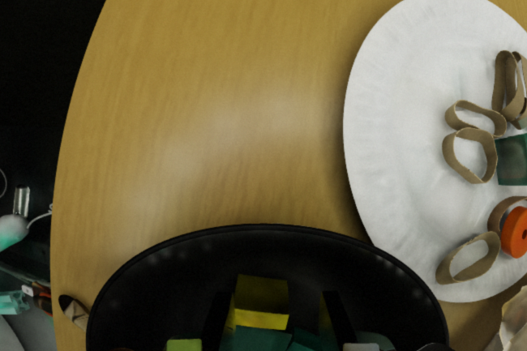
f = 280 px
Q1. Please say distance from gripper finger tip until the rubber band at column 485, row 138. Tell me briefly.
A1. Around 168 millimeters to the rubber band at column 485, row 138.

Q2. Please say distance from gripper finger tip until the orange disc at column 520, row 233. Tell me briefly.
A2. Around 170 millimeters to the orange disc at column 520, row 233.

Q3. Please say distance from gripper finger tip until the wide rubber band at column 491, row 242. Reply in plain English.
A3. Around 160 millimeters to the wide rubber band at column 491, row 242.

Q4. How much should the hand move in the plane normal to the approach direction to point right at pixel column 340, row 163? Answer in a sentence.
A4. The in-plane displacement from the gripper axis to pixel column 340, row 163 amounts to 39 millimeters right and 56 millimeters up.

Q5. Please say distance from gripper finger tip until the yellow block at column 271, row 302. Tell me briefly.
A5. Around 19 millimeters to the yellow block at column 271, row 302.

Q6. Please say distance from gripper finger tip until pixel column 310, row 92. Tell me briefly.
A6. Around 122 millimeters to pixel column 310, row 92.

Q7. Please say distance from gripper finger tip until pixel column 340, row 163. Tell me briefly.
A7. Around 91 millimeters to pixel column 340, row 163.

